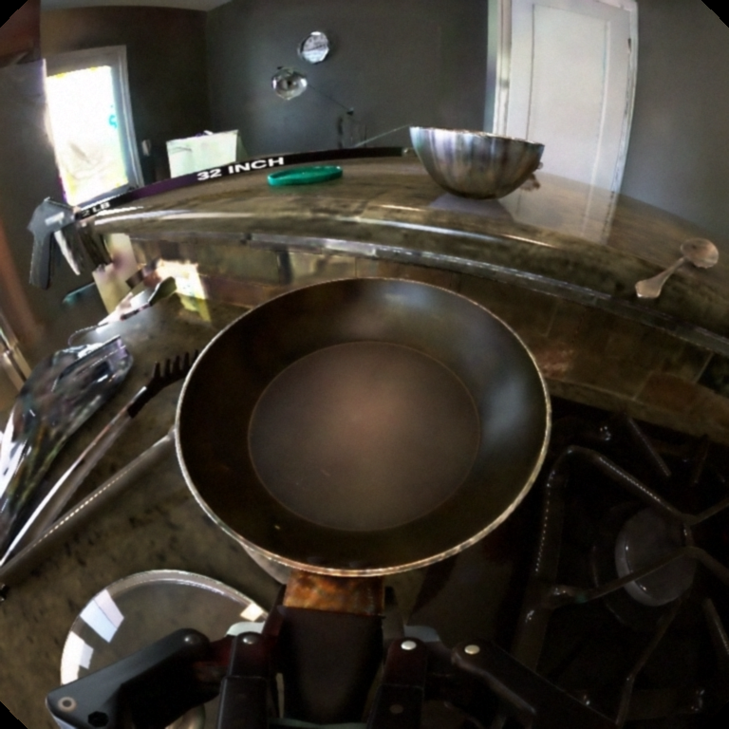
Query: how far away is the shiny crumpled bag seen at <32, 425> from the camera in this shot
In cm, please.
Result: 24.3 centimeters
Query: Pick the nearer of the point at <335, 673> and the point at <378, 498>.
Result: the point at <335, 673>
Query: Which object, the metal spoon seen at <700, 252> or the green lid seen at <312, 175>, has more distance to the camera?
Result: the green lid
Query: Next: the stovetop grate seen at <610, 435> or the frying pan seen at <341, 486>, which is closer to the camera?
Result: the frying pan
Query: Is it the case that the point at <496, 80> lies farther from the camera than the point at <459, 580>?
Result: yes
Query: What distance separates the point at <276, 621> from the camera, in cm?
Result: 9.3 centimeters
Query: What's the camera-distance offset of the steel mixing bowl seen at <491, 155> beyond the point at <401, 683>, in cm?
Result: 14.9 centimeters
